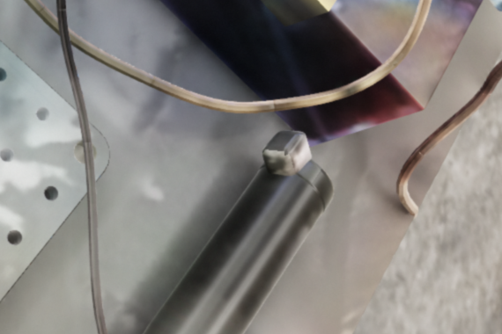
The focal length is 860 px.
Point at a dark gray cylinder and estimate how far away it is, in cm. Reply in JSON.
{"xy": [256, 228], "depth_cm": 41.0}
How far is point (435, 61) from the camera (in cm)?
42.2
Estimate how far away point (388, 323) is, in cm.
153.3
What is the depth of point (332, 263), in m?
0.477
